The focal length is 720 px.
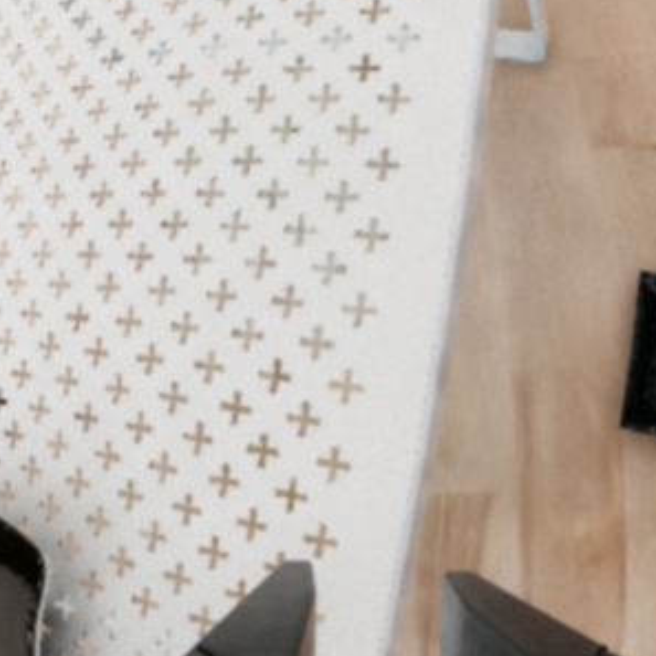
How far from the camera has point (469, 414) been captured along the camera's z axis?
11.35 inches

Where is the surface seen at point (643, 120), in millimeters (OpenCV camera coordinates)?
(134, -95, 284)

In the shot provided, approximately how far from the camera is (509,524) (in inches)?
10.82

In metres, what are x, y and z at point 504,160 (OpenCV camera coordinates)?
(0.076, -0.075, 0.302)

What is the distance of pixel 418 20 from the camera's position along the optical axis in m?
0.15

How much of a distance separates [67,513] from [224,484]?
0.16 metres

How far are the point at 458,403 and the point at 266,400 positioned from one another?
0.15 meters

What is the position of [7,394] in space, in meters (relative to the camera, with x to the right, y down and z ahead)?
(-0.084, 0.015, 0.176)

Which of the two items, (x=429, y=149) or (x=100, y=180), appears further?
(x=100, y=180)

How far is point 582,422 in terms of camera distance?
273mm

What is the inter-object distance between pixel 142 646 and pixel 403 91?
0.14 metres

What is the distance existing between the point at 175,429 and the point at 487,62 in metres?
0.11

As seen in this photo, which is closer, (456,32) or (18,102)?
(456,32)

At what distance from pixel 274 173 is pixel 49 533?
0.10 metres

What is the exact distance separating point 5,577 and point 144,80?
0.443 feet

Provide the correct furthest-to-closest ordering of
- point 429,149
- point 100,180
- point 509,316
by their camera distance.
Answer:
point 509,316 → point 100,180 → point 429,149

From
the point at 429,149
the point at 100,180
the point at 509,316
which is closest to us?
the point at 429,149

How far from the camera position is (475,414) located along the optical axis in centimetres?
28.7

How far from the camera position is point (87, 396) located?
0.17 m

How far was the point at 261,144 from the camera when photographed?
0.16 m

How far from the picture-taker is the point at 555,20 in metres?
0.30

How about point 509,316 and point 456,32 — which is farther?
point 509,316

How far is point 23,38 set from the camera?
0.651 ft
